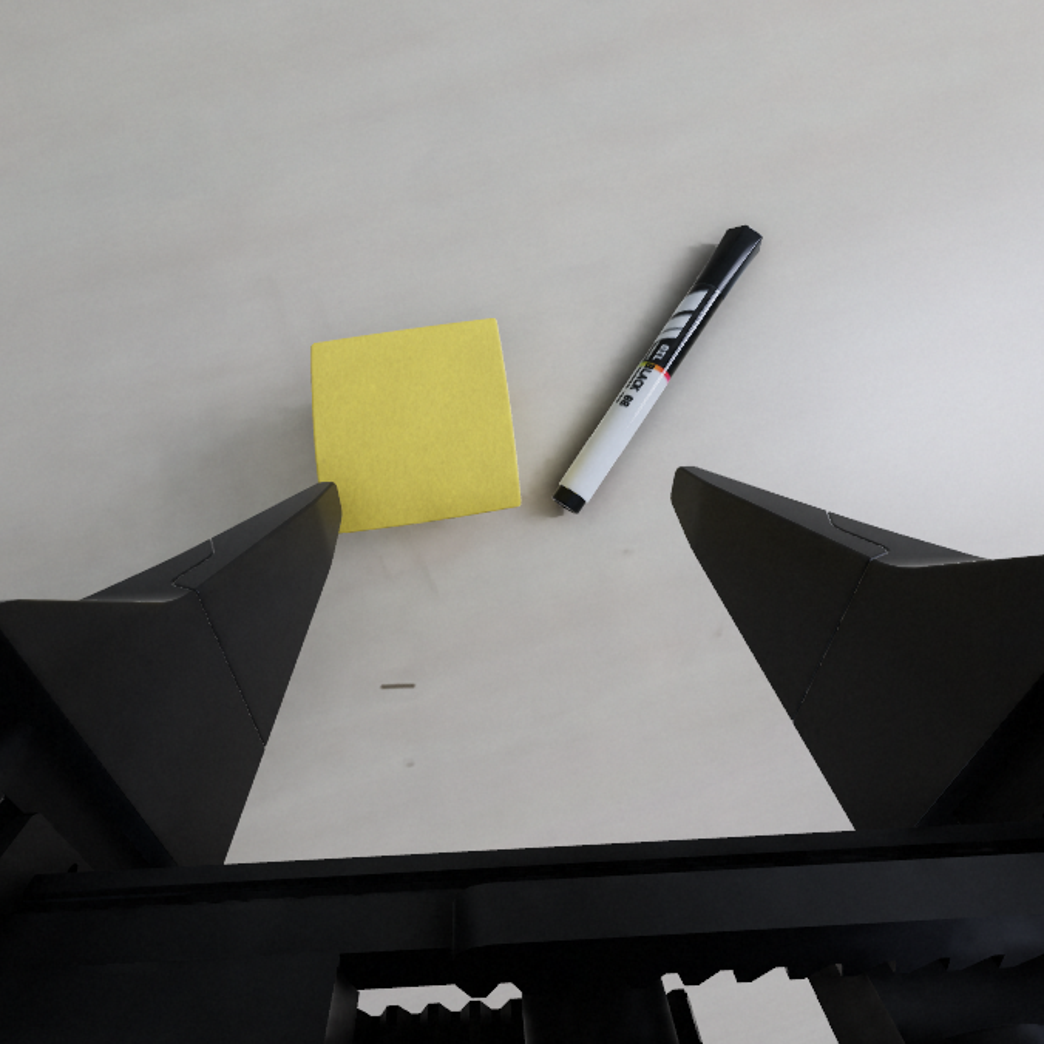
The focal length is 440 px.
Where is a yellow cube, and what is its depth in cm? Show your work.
Pixel: (416, 436)
Endpoints: (313, 440), (510, 412)
Size in pixels = √((510 - 313)² + (440 - 412)²) = 199 px
Actual size ≈ 6.1 cm
Depth = focal length × actual size / size in pixels = 440 × 6.1 / 199 = 13.5 cm
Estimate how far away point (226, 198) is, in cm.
19.7
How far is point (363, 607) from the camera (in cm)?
18.8
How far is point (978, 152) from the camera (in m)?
0.206
